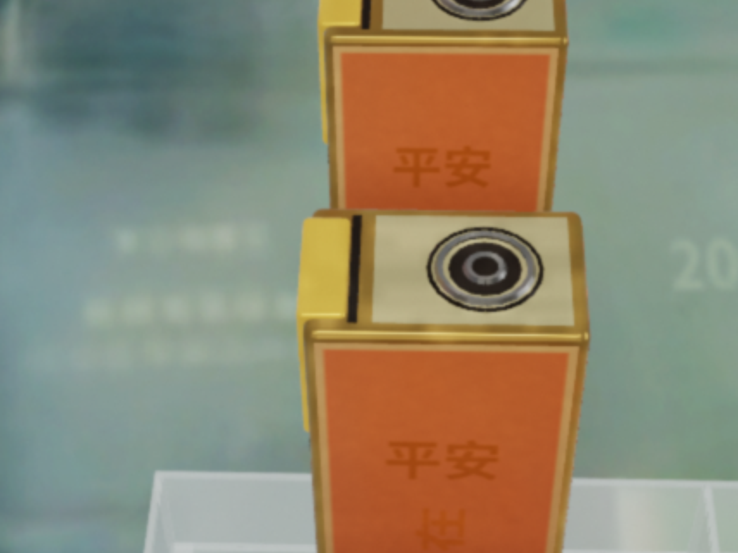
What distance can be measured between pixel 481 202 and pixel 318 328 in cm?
3.3

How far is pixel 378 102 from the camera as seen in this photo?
126mm

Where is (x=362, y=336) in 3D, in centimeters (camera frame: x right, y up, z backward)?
(0.0, -0.4, -10.3)

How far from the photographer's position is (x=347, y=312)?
104 millimetres

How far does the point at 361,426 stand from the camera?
0.109 m

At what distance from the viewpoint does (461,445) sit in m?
0.110

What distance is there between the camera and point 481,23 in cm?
12.3

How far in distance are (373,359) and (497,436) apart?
11 millimetres

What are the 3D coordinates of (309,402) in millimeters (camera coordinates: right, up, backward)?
(-4, -8, -108)

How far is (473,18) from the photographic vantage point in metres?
0.123

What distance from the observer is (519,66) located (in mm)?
123

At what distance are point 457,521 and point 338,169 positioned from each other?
0.030 meters

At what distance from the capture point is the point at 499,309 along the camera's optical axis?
0.341 ft

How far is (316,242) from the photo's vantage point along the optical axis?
10.8cm

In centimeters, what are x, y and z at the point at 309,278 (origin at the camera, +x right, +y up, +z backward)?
(-0.4, 0.0, -10.6)
